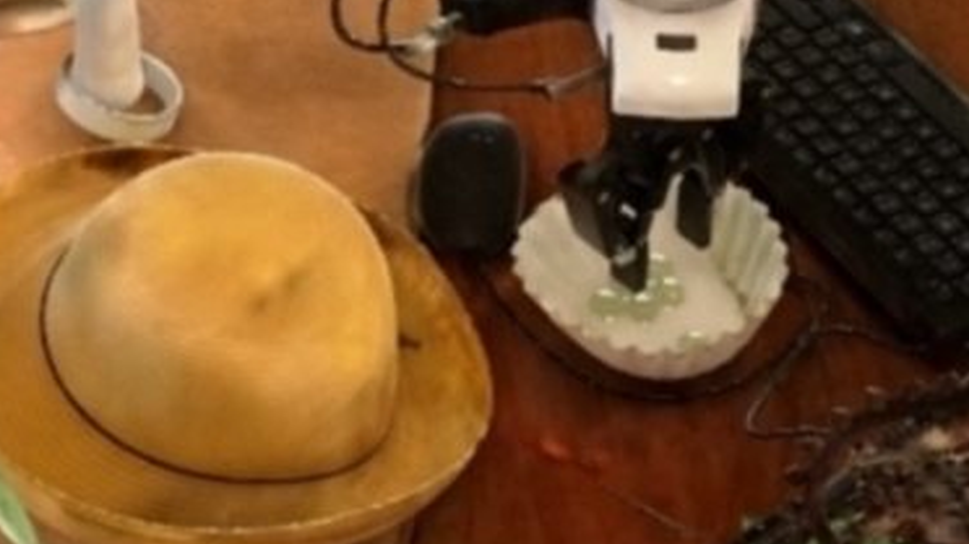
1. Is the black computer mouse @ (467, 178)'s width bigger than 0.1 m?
Nope
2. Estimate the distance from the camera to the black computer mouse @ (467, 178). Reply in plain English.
Along the camera's viewing axis, the black computer mouse @ (467, 178) is 2.52 m out.
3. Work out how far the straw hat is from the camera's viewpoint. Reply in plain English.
The depth of the straw hat is 2.30 m.
